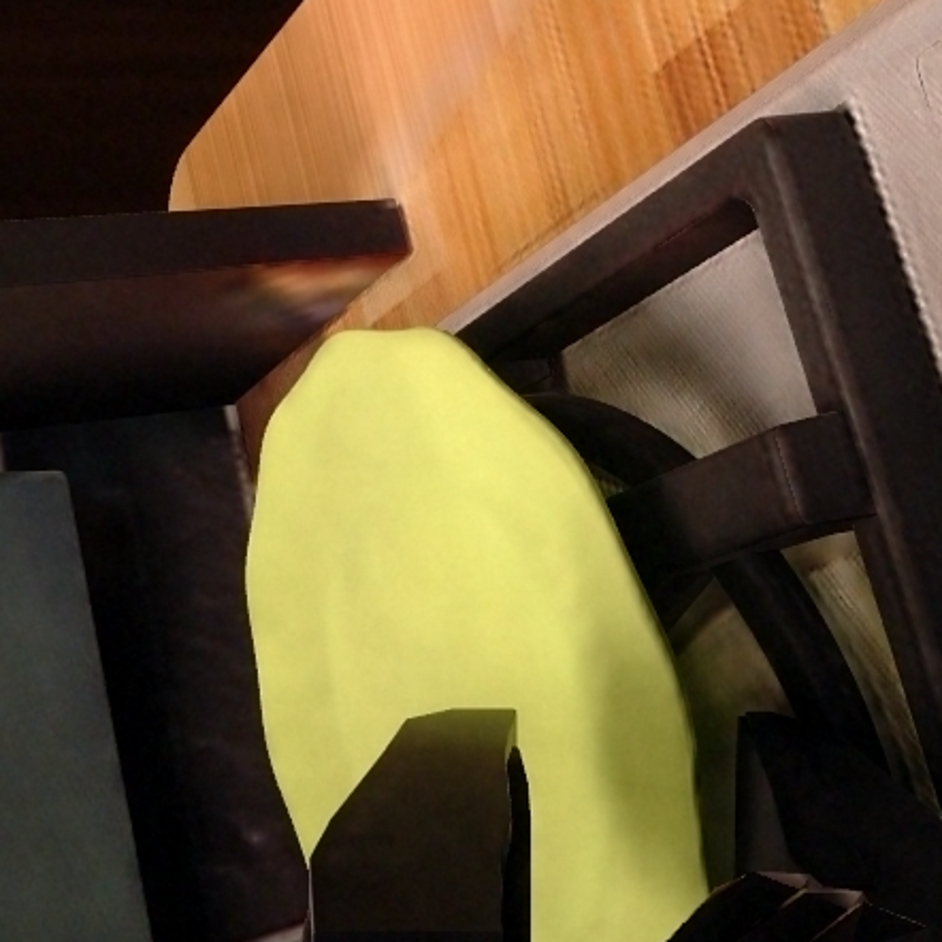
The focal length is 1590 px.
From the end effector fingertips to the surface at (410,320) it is 5 inches.
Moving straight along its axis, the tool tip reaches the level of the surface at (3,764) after 4 inches.
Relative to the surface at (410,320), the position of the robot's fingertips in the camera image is lower.
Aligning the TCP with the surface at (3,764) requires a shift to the left.
